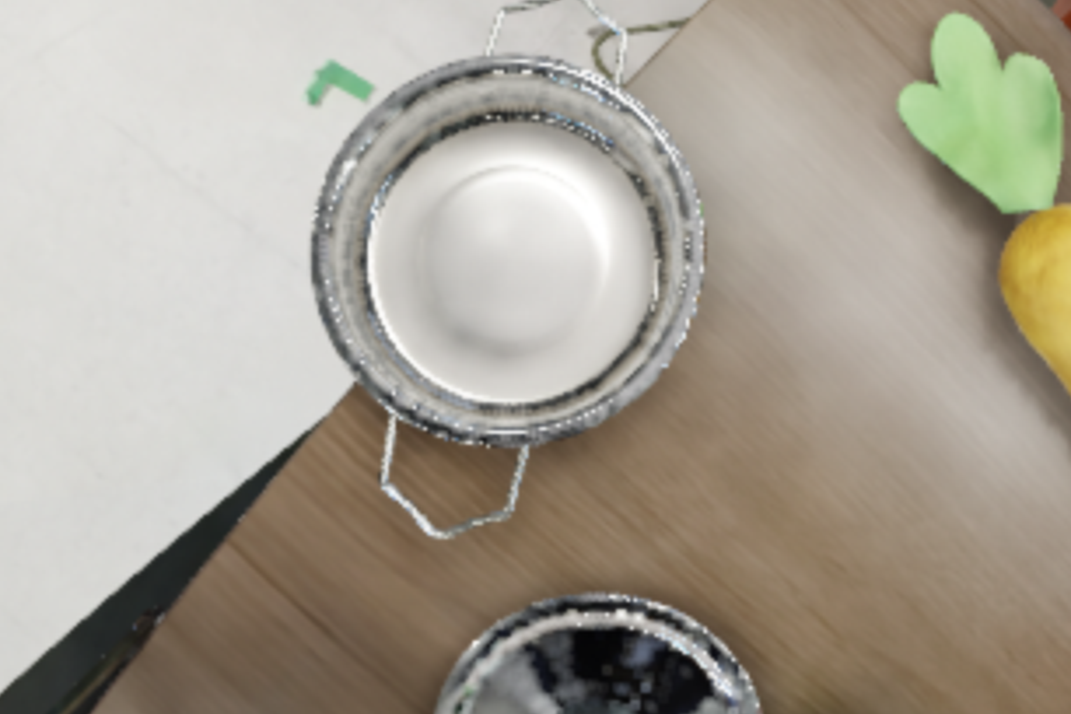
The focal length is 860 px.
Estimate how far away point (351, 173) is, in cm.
20.9
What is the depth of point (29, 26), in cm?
91.2
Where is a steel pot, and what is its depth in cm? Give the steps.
Location: (519, 278)
Endpoints: (364, 384), (650, 116)
Size in the image = √((650 - 364)² + (384 - 116)²) = 392 px
Physical size ≈ 9.8 cm
Distance = focal length × physical size / size in the image = 860 × 9.8 / 392 = 21.5 cm
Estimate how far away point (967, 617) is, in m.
0.247
